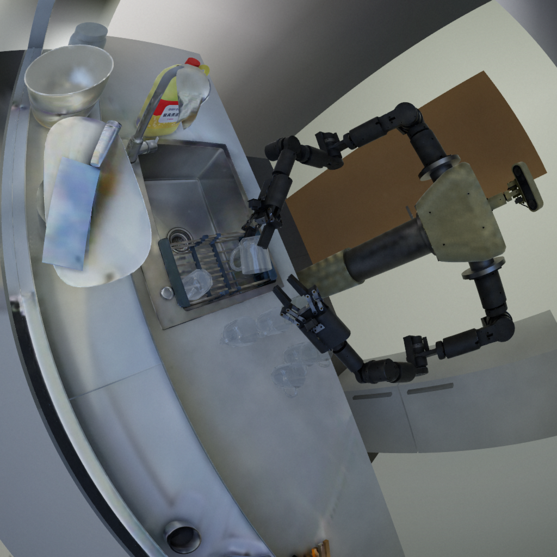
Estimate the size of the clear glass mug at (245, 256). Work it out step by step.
Physical size ≈ 9.6 cm
Opposite edges: (229, 259), (268, 252)
Size in pixels = √((268 − 229)² + (259 − 252)²) = 40 px
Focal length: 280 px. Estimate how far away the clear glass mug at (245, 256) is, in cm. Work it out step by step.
Distance = focal length × physical size / size in pixels = 280 × 9.6 / 40 = 67.2 cm
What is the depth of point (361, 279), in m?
1.060
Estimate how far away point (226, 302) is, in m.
0.776
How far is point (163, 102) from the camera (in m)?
0.653
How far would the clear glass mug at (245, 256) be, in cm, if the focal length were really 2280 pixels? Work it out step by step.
Distance = focal length × physical size / size in pixels = 2280 × 9.6 / 40 = 547.2 cm
